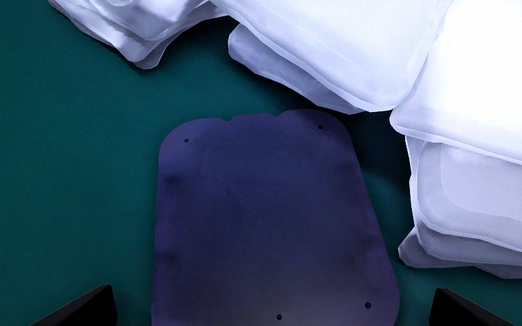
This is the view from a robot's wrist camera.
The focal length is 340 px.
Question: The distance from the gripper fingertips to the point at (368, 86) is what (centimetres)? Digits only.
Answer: 7.5

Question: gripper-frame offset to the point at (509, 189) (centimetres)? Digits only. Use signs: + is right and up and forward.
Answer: [7.0, 3.4, 1.0]

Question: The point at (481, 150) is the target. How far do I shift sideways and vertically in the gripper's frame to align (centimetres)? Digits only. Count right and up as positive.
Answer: [6.5, 4.3]

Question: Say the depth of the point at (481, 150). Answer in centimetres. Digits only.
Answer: 10.7

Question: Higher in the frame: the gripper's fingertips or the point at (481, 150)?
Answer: the point at (481, 150)

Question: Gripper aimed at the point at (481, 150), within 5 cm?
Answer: no

